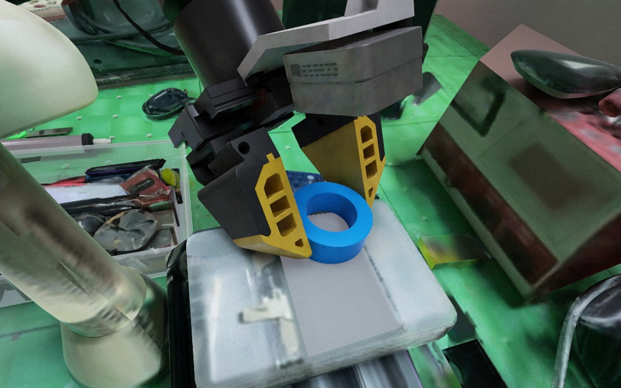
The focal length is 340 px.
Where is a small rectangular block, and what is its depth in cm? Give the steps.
Location: (441, 245)
Endpoints: (422, 253), (478, 246)
Size in the image = √((478 − 422)² + (253 − 246)²) = 56 px
Physical size ≈ 5.8 cm
Depth = focal length × physical size ÷ size in the image = 340 × 5.8 ÷ 56 = 35.2 cm
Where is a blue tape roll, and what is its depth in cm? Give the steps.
Location: (308, 202)
Endpoints: (327, 182), (346, 261)
Size in the image = √((346 − 327)² + (261 − 182)²) = 81 px
Physical size ≈ 5.2 cm
Depth = focal length × physical size ÷ size in the image = 340 × 5.2 ÷ 81 = 21.8 cm
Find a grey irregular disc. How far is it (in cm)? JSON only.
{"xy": [125, 236], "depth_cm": 26.8}
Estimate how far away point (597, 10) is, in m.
0.624
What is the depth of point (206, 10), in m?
0.168
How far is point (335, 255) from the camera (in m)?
0.194
